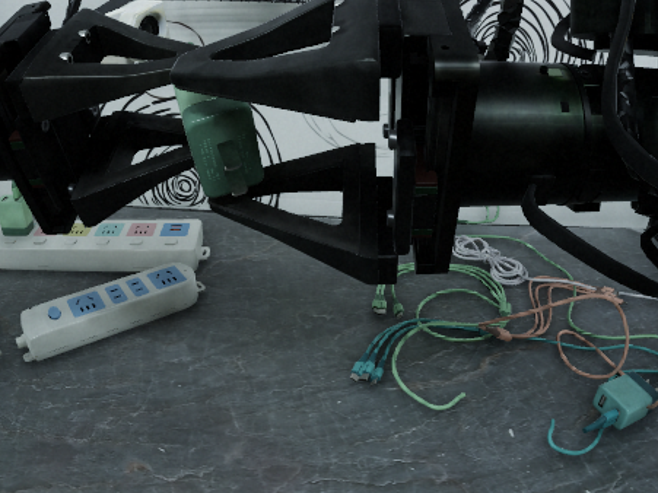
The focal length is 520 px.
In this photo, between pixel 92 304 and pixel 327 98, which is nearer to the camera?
pixel 327 98

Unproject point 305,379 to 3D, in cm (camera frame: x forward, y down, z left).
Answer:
(44.6, 11.7, 2.2)

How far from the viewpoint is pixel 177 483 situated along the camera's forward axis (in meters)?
0.342

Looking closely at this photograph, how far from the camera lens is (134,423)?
15.29 inches

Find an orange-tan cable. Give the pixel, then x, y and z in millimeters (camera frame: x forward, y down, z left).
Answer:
(495,330), at (462, 80, -152)

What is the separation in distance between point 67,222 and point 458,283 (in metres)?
0.446

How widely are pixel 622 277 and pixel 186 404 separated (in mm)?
359

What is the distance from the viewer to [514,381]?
44.1 cm

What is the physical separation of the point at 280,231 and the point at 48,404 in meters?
0.323

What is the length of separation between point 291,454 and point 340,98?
306 millimetres

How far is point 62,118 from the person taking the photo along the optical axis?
22.3 centimetres

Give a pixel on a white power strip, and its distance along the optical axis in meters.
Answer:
(117,307), 0.473 meters

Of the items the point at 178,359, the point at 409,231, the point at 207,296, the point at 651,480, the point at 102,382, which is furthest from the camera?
the point at 207,296

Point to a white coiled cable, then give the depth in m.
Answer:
[498, 258], 0.605 m

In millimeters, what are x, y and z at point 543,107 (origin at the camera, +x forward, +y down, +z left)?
(161, -47, -73)

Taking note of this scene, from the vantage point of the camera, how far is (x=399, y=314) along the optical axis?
1.719ft

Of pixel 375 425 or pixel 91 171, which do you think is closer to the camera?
pixel 91 171

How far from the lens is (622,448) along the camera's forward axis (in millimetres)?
359

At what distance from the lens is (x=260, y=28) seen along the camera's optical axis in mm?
175

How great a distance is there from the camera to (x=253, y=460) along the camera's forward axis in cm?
36.7

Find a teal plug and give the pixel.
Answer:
(628, 406)
